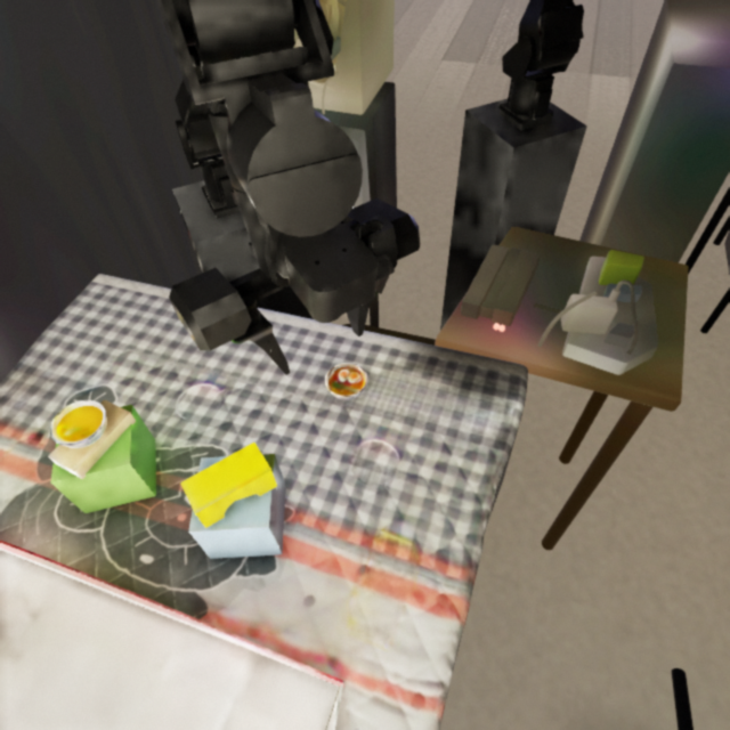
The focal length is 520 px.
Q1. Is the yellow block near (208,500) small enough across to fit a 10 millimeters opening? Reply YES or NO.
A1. NO.

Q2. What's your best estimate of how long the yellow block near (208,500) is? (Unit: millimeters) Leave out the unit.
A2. 59

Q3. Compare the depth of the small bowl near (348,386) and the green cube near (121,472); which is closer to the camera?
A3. green cube

